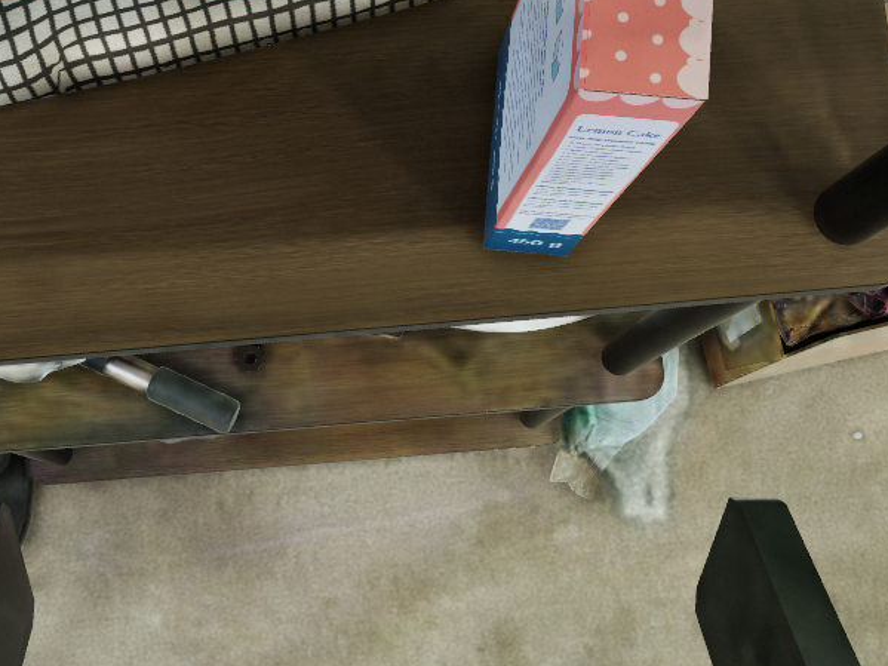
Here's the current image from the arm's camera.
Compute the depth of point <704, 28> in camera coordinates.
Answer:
about 29.5 cm
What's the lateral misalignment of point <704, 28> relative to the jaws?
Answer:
10.4 cm right
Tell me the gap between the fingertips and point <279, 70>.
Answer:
about 37.0 cm
